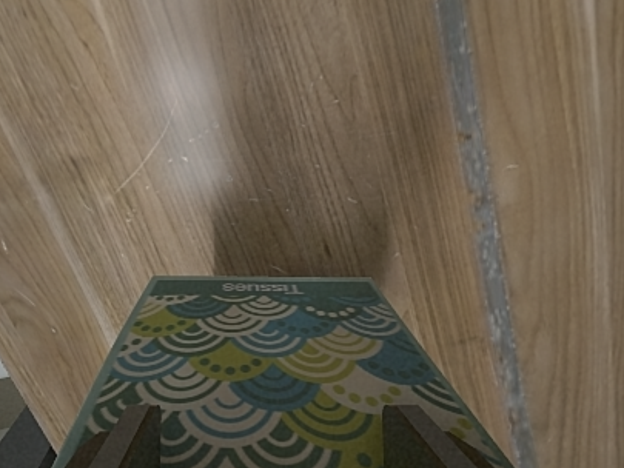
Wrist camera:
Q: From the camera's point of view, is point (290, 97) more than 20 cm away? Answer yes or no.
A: yes
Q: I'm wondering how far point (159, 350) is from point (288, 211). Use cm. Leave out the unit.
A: 18.1
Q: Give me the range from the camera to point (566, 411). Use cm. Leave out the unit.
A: 42.5
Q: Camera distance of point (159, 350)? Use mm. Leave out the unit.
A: 111
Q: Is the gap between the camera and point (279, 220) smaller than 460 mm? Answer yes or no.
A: yes
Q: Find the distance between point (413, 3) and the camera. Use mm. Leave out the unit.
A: 235
